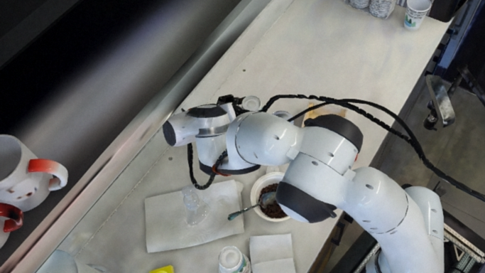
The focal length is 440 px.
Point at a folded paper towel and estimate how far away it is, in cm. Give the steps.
Location: (275, 260)
Opposite edges: (251, 266), (293, 261)
Size in the image = √((293 − 251)² + (266 − 261)²) = 42 px
Actual size ≈ 12.1 cm
Distance = focal length × actual size ÷ size in the image = 440 × 12.1 ÷ 42 = 126.8 cm
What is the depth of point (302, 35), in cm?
172.4
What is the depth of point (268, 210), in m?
1.316
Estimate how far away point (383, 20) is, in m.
1.755
